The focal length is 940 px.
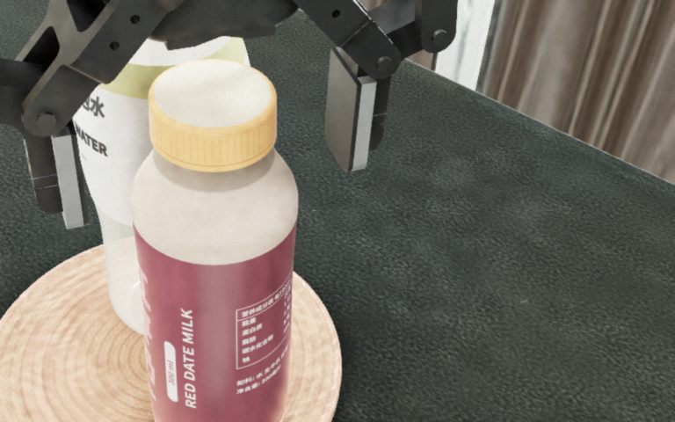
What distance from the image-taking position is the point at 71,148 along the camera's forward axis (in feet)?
0.867

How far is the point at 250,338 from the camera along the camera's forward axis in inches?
12.72

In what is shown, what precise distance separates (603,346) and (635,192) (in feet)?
0.405

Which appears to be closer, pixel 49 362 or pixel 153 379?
pixel 153 379

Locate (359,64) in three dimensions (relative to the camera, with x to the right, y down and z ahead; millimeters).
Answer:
(7, -44, 283)

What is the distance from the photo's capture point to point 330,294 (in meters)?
0.457

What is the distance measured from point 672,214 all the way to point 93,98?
33.7 cm

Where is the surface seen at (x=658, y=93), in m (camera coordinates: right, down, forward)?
(0.367, -0.134, 1.070)

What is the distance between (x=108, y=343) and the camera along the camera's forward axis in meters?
0.412

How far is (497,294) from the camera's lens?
18.31 inches

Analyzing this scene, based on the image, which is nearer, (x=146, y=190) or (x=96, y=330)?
(x=146, y=190)

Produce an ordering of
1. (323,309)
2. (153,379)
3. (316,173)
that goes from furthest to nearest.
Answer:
(316,173), (323,309), (153,379)

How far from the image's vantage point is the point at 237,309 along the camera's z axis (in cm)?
31.1

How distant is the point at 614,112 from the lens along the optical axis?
111.0 cm

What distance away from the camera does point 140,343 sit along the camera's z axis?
0.414 metres

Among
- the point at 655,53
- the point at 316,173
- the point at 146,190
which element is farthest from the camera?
the point at 655,53

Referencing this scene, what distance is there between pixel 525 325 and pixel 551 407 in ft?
0.156

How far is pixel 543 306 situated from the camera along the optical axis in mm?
462

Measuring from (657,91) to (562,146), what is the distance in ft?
1.862

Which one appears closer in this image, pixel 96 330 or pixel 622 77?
pixel 96 330

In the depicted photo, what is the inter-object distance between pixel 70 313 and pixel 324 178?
0.163 metres

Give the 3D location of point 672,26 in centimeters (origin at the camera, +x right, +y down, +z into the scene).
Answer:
(36.3, -19.9, 101.6)

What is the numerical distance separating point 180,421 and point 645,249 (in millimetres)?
273
